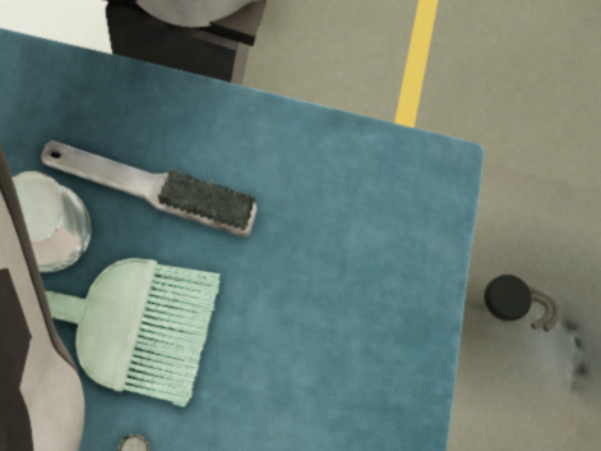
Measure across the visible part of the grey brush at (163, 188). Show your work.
Real span ≈ 20.9 cm
Opposite edges: (43, 148), (253, 218)
Span in the image = √((253 − 43)² + (218 − 148)²) = 221 px
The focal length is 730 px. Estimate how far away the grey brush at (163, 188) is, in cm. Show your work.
Depth = focal length × real span ÷ span in the image = 730 × 20.9 ÷ 221 = 69.0 cm
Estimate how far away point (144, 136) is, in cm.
70.8
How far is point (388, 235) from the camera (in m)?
0.714
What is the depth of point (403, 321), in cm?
69.2
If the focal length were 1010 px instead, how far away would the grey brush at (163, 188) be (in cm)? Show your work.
Depth = focal length × real span ÷ span in the image = 1010 × 20.9 ÷ 221 = 95.5 cm
